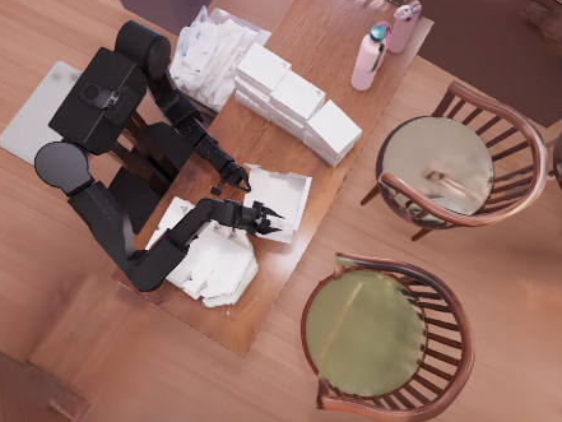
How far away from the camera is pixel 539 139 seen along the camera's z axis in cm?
150.9

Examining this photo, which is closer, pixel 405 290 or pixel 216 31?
pixel 405 290

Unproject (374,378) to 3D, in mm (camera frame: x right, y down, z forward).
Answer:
(388, 696, 1559)

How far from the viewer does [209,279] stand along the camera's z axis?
140.7cm

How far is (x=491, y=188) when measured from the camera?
174.9 centimetres

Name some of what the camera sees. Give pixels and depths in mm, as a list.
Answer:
- plastic bags [196,47]: 1837 mm
- white box [298,128]: 1425 mm
- chair [459,170]: 1750 mm

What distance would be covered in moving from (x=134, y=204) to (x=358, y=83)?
1.280 meters

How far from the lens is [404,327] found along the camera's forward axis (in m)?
1.601

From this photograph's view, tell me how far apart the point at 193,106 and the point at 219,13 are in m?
0.888

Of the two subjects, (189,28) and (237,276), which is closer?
(237,276)

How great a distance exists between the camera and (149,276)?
1077mm

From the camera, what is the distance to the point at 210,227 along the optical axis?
1444mm

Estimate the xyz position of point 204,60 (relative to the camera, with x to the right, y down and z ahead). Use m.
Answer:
(-0.361, -0.712, 1.829)

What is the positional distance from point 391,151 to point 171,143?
3.819 feet

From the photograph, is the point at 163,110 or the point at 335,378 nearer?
the point at 163,110

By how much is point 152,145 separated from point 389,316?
1224 millimetres

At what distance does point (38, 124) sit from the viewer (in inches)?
74.17

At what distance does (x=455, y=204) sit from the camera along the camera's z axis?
1.718 metres
